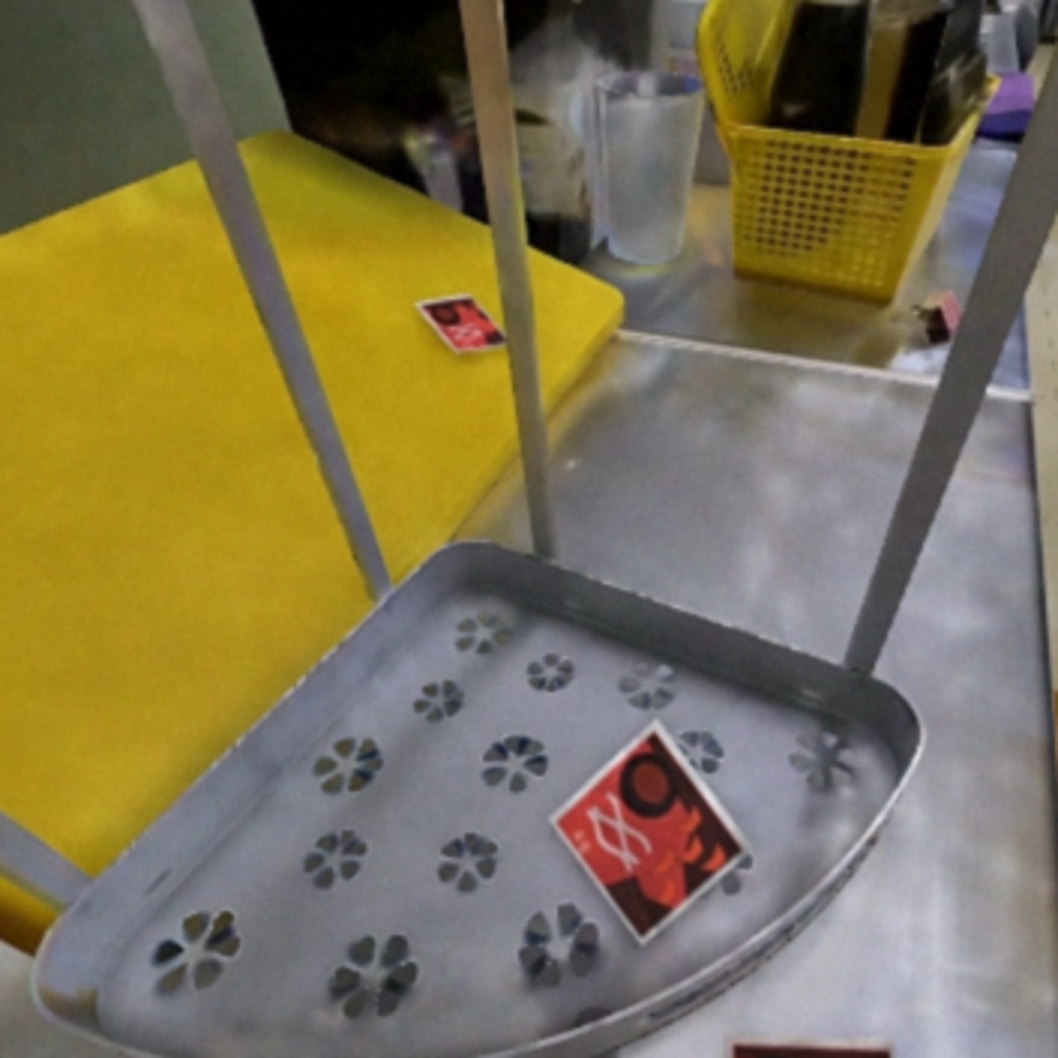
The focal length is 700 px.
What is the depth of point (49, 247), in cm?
45.5
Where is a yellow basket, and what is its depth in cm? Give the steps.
Location: (882, 172)
Opposite edges: (707, 0), (986, 110)
Size in the image = √((986 - 707)² + (110 - 0)²) = 300 px
Physical size ≈ 26.1 cm
Distance from the camera = focal length · physical size / size in the image = 700 · 26.1 / 300 = 60.9 cm
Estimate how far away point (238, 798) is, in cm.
26.9
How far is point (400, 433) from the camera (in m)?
0.437
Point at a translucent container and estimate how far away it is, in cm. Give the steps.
Location: (654, 118)
Opposite edges: (602, 167), (695, 167)
Size in the image = 695 - 602 = 93 px
Physical size ≈ 9.0 cm
Distance from the camera = focal length · physical size / size in the image = 700 · 9.0 / 93 = 67.7 cm
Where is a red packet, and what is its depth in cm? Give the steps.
Location: (633, 834)
Opposite edges: (602, 768), (698, 897)
Size in the image = √((698 - 602)² + (897 - 768)²) = 161 px
Physical size ≈ 6.1 cm
Distance from the camera = focal length · physical size / size in the image = 700 · 6.1 / 161 = 26.5 cm
